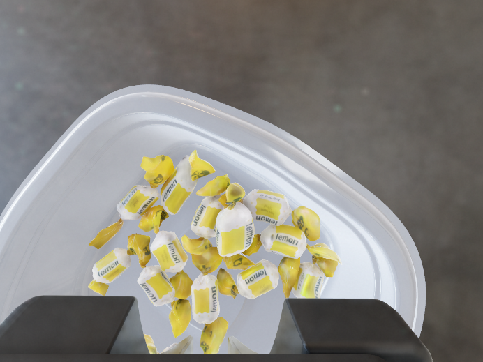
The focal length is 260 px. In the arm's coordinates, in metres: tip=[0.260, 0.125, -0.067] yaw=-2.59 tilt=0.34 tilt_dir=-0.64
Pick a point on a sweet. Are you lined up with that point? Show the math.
Sweet: at (214, 338)
Spot straight below the gripper: (214, 329)
Error right in the picture: about 0.001 m
Error up in the picture: about -0.004 m
Picture right, in the arm's axes = (cos(yaw), sin(yaw)) = (cos(-2.59), sin(-2.59)) = (-0.852, -0.524)
Picture up, in the arm's axes = (-sin(yaw), cos(yaw)) = (0.524, -0.852)
Move = error right * picture right + error up * picture up = 0.001 * (-0.852, -0.524) + (-0.004) * (0.524, -0.852) = (-0.003, 0.003) m
Goal = tip + move = (0.260, 0.125) + (-0.003, 0.003) = (0.257, 0.128) m
Distance to move = sqrt((-0.003)^2 + 0.003^2) = 0.004 m
Lined up (within 0.02 m)? 0.004 < 0.02, so yes
